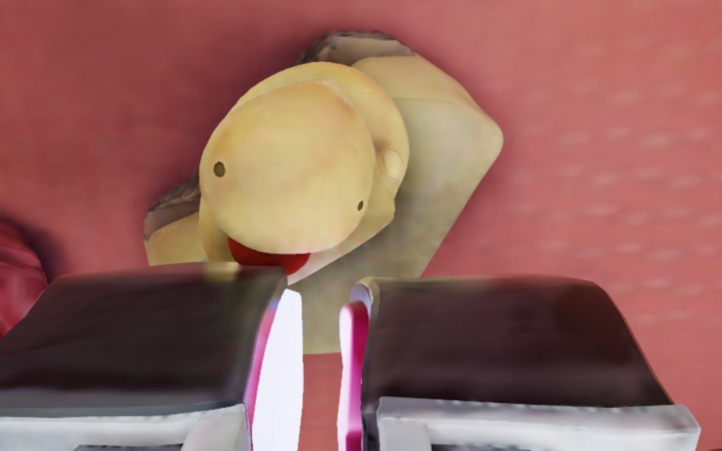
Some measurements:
Q1. Does the hand's line of travel pass the point at column 614, row 90 at a distance of 3 centimetres or less? Answer yes or no.
A1. no

Q2. Tell me the along-axis distance from the gripper's tips to the point at column 614, row 90. Roughly is fine. Tell me briefly.
A2. Approximately 4 centimetres.

Q3. Is the point at column 256, row 59 positioned less than 6.7 centimetres from the arm's fingertips? Answer yes or no.
A3. yes

Q4. From the wrist camera view, is the point at column 694, row 332 on the gripper's left side? Answer yes or no.
A4. no

Q5. Tell me whether the hand should shift up or down, as the wrist camera sees it, to point at the point at column 694, row 332. Tell me briefly.
A5. Go down to aim at the point at column 694, row 332.

Q6. Along the direction of approach, how far does the point at column 694, row 332 lie ahead of the tips? Roughly is fine. Tell me briefly.
A6. That'd be 4 centimetres.

